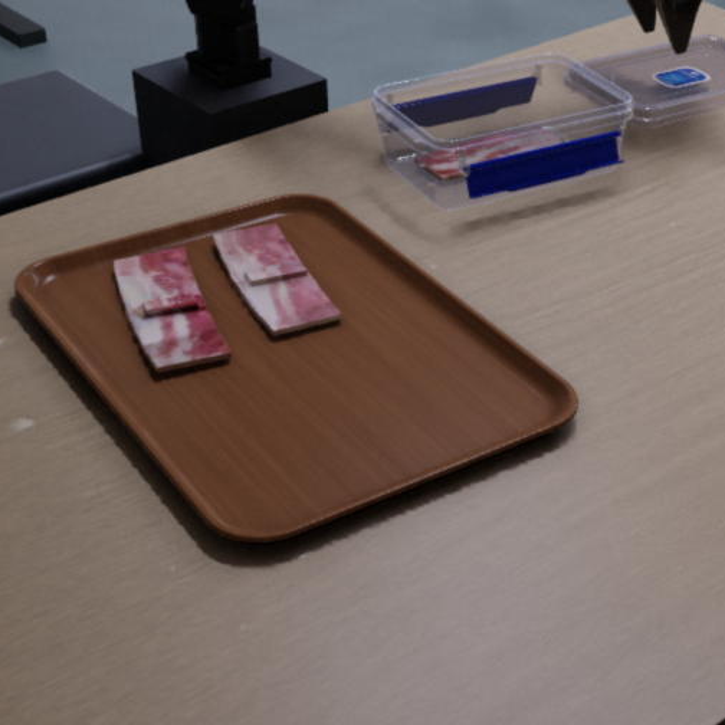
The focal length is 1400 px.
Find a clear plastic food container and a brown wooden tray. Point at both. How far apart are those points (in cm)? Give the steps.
Clear plastic food container: at (427, 144), depth ~ 115.2 cm
Brown wooden tray: at (354, 422), depth ~ 93.4 cm
Gap across the image ~ 23.0 cm
Depth gap = 115.2 - 93.4 = 21.8 cm
Total distance = sqrt(gap across the image**2 + depth gap**2) = sqrt(23.0**2 + 21.8**2) = 31.7 cm
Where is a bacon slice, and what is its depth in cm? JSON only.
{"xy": [167, 331], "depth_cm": 100.5}
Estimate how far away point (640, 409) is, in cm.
96.7
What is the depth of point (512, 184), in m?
1.187
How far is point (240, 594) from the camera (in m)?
0.801
